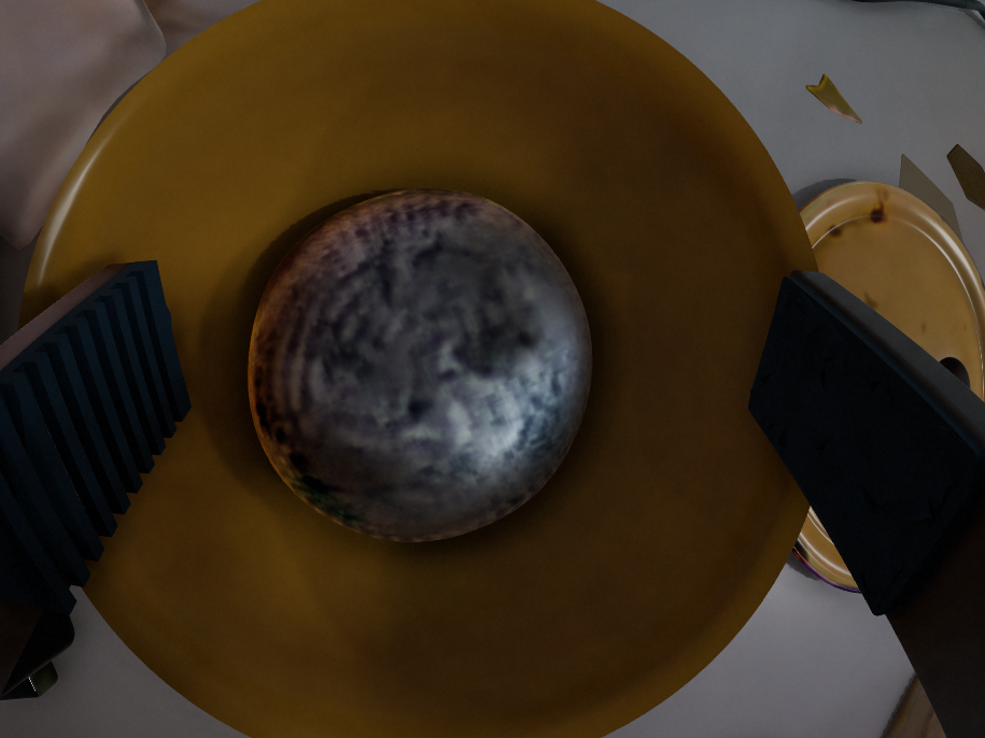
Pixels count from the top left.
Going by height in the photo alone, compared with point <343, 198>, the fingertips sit lower.
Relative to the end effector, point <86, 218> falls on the left.
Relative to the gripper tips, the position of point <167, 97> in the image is higher.
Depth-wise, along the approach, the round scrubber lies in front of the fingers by 41 millimetres.
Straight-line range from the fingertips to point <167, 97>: 69 millimetres.
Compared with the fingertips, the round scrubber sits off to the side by 6 millimetres to the left.
